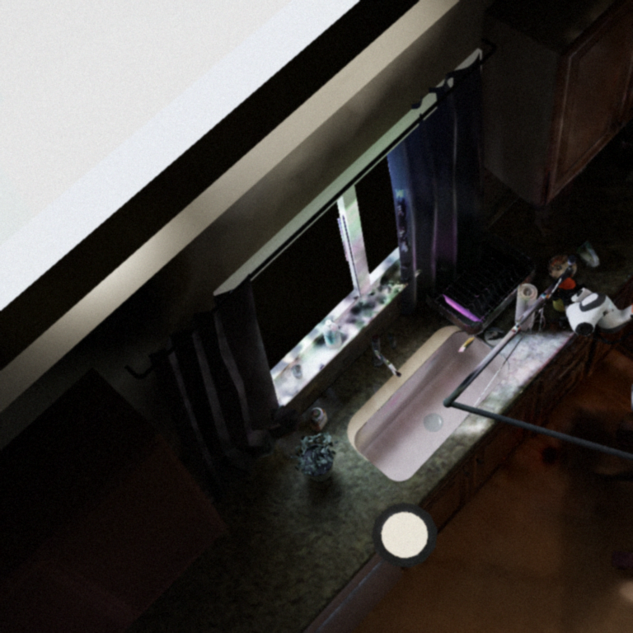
The depth of the spot at column 518, row 604 is 15.2 feet.
The depth of the cabinet door located at column 591, row 97 is 11.8 feet.
The depth of the spot at column 554, row 98 is 11.1 feet.
The depth of the potted plant located at column 315, row 464 is 12.8 feet.
The depth of the spot at column 466, row 68 is 11.0 feet.
The depth of the spot at column 625, row 531 is 15.5 feet.
